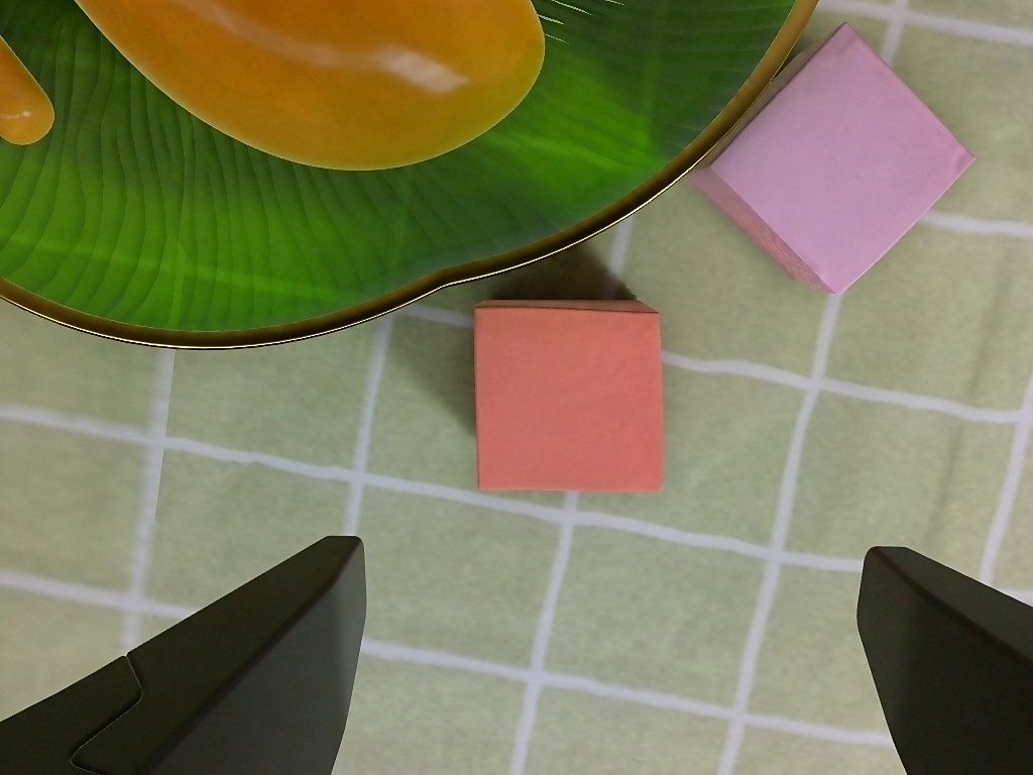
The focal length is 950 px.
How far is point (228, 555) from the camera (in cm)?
21.6
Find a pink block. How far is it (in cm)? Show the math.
Pixel: (857, 191)
Edges: (753, 241), (908, 86)
Span in pixels = sqrt((908 - 753)^2 + (241 - 86)^2) = 219 px
Physical span: about 4.0 cm
Depth = focal length * physical span / span in pixels = 950 * 4.0 / 219 = 17.4 cm
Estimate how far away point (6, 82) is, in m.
0.174
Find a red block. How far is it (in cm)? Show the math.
Pixel: (553, 404)
Edges: (568, 299), (568, 490)
Span in pixels = 490 - 299 = 191 px
Physical span: about 3.6 cm
Depth = focal length * physical span / span in pixels = 950 * 3.6 / 191 = 17.9 cm
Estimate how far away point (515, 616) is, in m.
0.217
